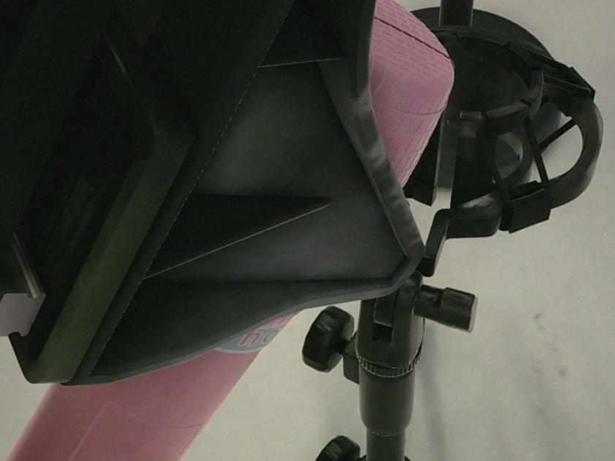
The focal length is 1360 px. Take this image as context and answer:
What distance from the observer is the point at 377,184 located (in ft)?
0.751

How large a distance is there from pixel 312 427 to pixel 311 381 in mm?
23

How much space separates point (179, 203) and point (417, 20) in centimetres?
9.1

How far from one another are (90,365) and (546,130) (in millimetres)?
498

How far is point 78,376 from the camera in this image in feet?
0.667

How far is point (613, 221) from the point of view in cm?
65.6

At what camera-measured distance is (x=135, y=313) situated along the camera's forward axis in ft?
0.717

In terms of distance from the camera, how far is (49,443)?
29.0 centimetres

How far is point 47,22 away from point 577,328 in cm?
48.4

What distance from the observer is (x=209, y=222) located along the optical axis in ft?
0.691

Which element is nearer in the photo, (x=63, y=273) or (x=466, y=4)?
(x=63, y=273)

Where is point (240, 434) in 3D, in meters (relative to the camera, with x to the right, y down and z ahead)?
(-0.029, 0.089, 0.595)

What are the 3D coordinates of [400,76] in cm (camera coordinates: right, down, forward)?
(1.6, -2.7, 23.5)

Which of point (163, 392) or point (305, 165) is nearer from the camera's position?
point (305, 165)

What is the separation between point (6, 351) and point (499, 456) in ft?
0.752

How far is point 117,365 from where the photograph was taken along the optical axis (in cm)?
20.8

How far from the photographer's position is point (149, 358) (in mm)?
212

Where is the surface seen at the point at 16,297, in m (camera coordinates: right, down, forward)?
(-0.041, 0.009, 0.192)

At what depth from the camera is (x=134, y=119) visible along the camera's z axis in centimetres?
17.8

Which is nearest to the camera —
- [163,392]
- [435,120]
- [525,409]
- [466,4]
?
[435,120]

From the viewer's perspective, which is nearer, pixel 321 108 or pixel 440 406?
pixel 321 108

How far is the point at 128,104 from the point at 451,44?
299 mm

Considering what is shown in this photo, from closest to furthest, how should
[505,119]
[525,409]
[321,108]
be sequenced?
1. [321,108]
2. [505,119]
3. [525,409]
